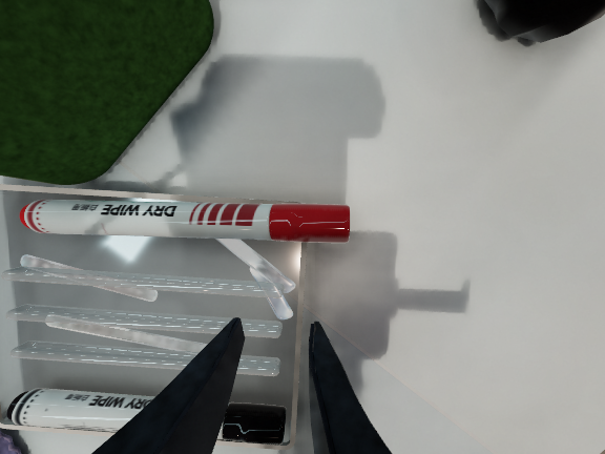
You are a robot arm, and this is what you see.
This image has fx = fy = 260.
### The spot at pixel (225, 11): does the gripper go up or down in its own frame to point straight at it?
Up.

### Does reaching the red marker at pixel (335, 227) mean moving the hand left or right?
Right.

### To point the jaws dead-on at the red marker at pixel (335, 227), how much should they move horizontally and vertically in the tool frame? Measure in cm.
Right by 2.3cm and up by 4.5cm.

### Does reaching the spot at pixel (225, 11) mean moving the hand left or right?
Left.

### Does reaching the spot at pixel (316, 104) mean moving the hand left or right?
Right.

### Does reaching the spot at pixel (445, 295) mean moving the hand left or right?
Right.

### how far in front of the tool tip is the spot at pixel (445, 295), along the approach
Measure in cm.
2.7cm.

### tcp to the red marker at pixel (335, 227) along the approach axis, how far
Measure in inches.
0.3in.

